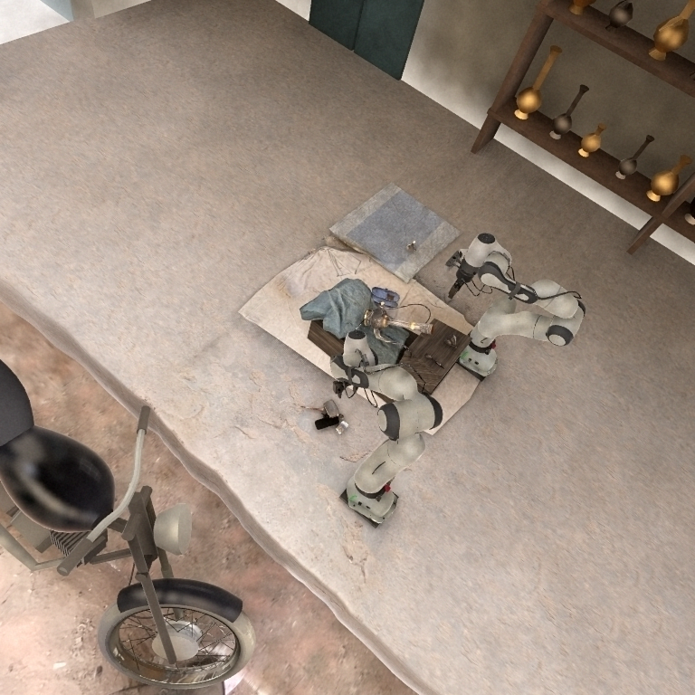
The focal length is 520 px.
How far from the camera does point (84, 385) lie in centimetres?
260.7

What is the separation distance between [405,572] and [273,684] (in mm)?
680

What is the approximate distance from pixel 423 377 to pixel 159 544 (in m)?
1.270

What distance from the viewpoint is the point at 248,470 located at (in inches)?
86.37

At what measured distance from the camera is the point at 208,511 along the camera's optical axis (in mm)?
2414

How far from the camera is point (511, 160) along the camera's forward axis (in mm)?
3720

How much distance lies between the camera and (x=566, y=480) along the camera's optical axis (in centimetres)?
246.8

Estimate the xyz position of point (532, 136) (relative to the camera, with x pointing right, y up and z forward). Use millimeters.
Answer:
(1184, 1351, 3337)

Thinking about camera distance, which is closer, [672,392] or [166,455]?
[166,455]

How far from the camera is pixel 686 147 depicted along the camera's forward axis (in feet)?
10.228

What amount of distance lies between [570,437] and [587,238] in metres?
1.511

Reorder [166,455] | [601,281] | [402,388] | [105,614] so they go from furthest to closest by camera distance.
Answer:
[601,281]
[166,455]
[105,614]
[402,388]

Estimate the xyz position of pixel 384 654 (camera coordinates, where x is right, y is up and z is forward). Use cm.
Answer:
(14.6, -122.2, 207.5)

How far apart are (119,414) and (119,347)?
1.300 feet

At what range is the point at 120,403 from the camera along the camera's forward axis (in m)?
2.581

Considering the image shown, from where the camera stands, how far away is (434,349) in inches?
90.99

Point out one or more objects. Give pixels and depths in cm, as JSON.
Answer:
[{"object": "ornate ewer", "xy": [378, 316], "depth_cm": 234.4}, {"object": "blue grey mat", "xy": [383, 223], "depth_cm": 310.9}]

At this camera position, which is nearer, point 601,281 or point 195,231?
point 195,231
